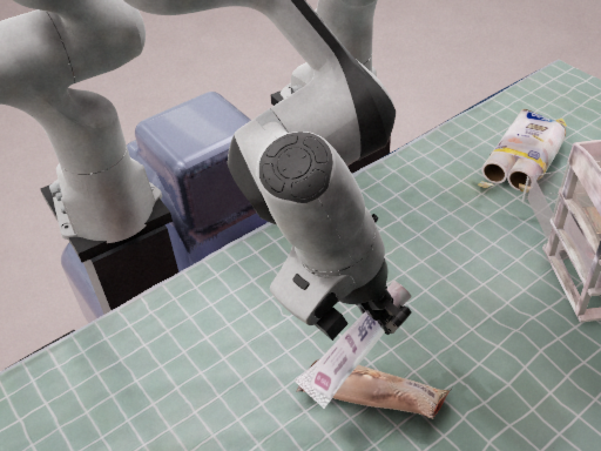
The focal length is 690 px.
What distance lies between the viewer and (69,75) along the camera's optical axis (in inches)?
38.27

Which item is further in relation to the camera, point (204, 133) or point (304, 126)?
point (204, 133)

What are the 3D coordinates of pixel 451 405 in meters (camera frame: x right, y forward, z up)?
(0.205, 0.941, -0.245)

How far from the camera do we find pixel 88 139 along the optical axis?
3.429 ft

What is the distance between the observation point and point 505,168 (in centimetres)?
122.3

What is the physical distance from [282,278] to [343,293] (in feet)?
0.222

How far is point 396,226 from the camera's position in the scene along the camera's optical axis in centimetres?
119.1

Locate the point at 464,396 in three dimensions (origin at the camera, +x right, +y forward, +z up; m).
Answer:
(0.225, 0.950, -0.234)

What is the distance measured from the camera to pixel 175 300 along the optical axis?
109.7cm

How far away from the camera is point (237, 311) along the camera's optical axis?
1075 millimetres

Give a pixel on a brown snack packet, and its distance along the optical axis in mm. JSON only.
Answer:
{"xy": [377, 388], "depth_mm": 927}

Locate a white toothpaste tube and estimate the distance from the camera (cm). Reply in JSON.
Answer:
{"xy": [352, 341], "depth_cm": 87.4}

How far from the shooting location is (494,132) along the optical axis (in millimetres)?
1361

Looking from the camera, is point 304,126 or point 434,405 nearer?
point 304,126

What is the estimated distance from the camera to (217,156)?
1326mm

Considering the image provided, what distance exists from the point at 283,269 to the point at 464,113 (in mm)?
802

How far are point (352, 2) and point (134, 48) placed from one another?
0.356 meters

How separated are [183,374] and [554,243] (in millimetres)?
608
